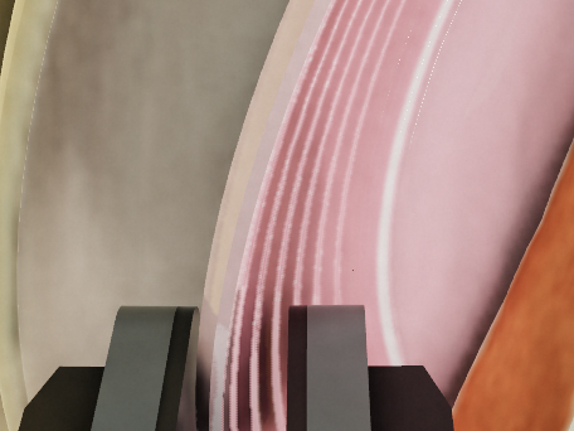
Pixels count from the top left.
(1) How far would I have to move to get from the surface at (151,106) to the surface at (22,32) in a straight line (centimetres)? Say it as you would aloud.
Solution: three centimetres
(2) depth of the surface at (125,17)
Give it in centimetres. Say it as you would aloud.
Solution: thirteen centimetres
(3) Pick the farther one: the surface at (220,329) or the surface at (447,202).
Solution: the surface at (447,202)
